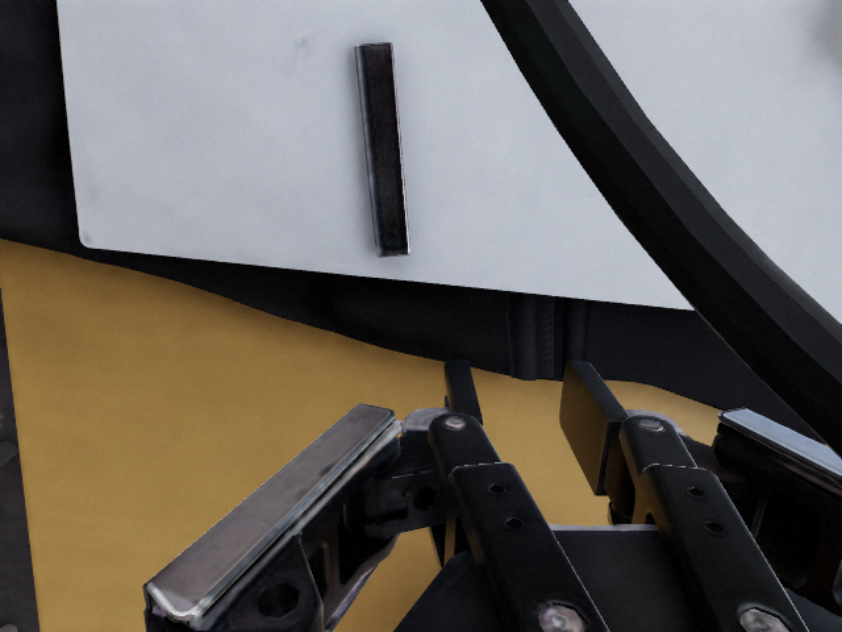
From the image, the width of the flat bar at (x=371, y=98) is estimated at 0.010 m.
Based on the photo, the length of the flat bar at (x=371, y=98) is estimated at 0.058 m.
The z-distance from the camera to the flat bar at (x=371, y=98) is 0.156 m.
